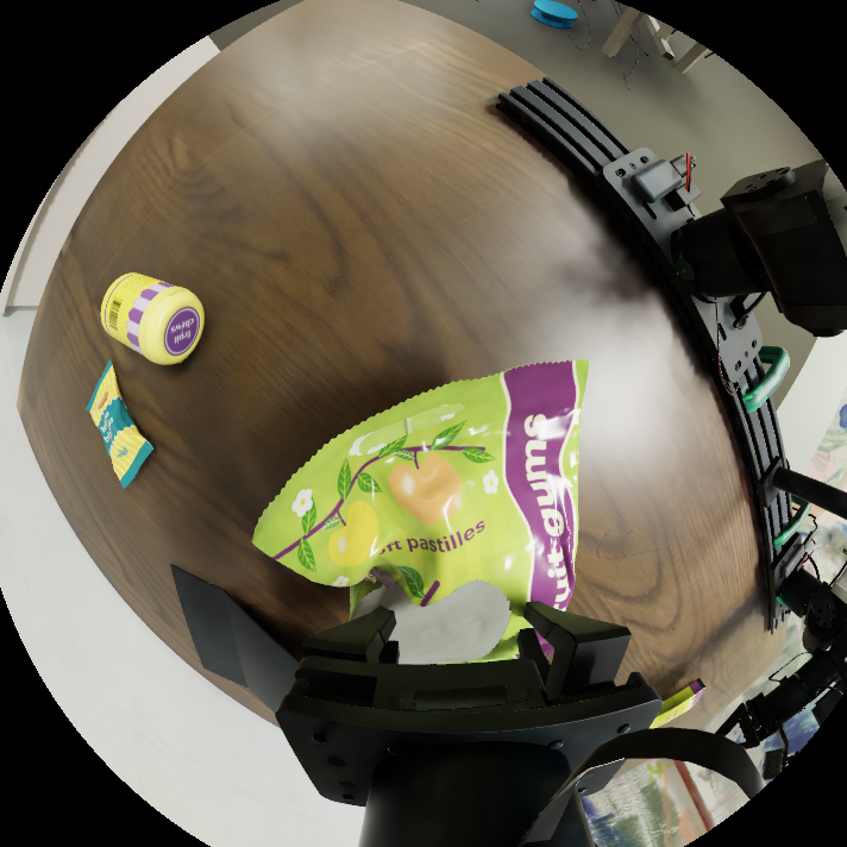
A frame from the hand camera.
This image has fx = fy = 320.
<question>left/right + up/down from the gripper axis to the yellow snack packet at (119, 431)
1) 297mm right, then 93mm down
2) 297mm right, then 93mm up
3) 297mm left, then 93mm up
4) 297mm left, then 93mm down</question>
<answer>3)</answer>
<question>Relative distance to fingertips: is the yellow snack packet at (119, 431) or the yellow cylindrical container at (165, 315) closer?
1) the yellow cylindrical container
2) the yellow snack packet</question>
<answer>1)</answer>
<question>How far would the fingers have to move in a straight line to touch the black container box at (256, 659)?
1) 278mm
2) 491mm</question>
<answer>1)</answer>
